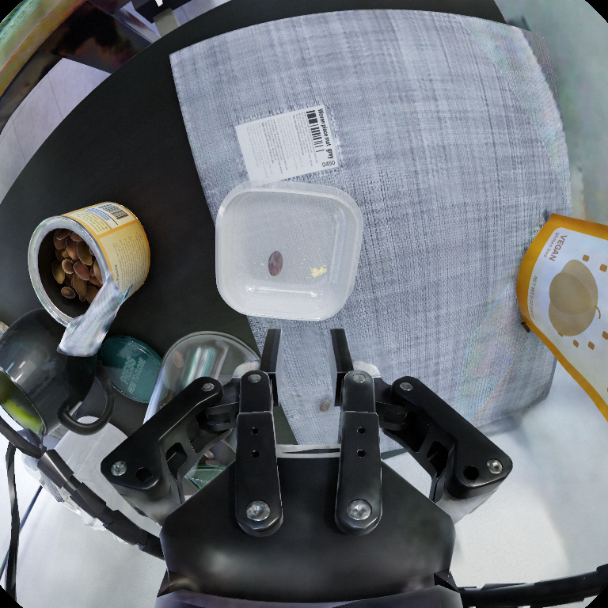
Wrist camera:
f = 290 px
what's the gap in depth from pixel (264, 388) to pixel (193, 312)
Answer in centimetres. -> 12.3cm
the camera and the yellow open can located at (123, 278) less than 10cm apart? (yes/no) -> No
What depth does the camera see pixel (303, 119) at? Answer in centimetres. -> 16.3cm
Can you measure pixel (200, 248) to the yellow open can located at (123, 278)? Answer in centimetres. -> 6.2cm
